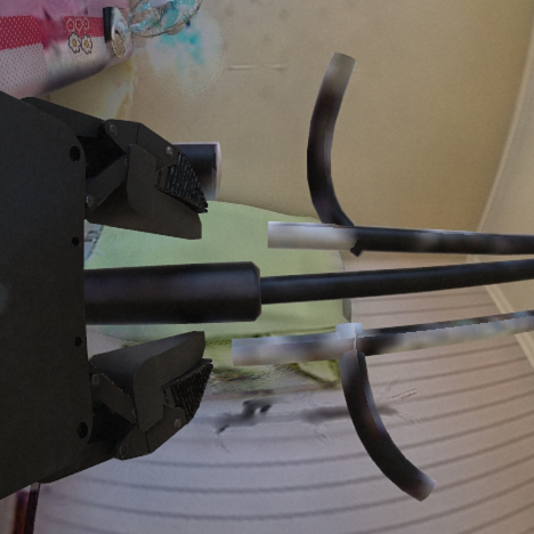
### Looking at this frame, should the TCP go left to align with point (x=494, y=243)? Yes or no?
No

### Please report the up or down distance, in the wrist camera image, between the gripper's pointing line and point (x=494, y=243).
Up by 2.8 centimeters

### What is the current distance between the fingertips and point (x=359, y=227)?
10.2 centimeters

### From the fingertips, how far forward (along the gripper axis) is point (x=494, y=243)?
3.4 centimeters

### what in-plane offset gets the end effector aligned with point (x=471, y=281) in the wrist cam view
Right by 16.7 centimeters, up by 0.2 centimeters

